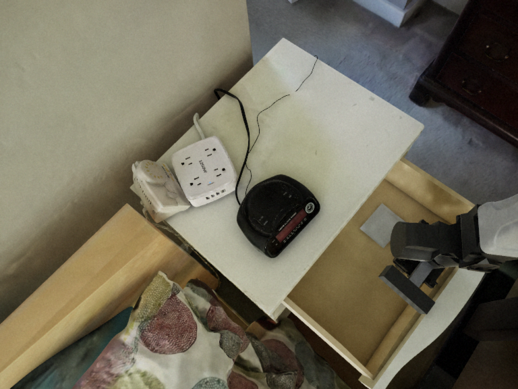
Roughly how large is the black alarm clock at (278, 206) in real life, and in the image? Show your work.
Real span ≈ 13.6 cm
Endpoints: (247, 240), (301, 183)
Span in pixels = √((301 − 247)² + (240 − 183)²) = 79 px
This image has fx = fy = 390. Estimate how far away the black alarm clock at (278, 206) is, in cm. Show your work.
Depth = focal length × real span / span in pixels = 390 × 13.6 / 79 = 67.1 cm
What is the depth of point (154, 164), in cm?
70.2
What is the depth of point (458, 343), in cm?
109.7
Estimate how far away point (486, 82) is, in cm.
125.6
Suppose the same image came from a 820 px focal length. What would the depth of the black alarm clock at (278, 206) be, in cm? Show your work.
Depth = focal length × real span / span in pixels = 820 × 13.6 / 79 = 141.2 cm
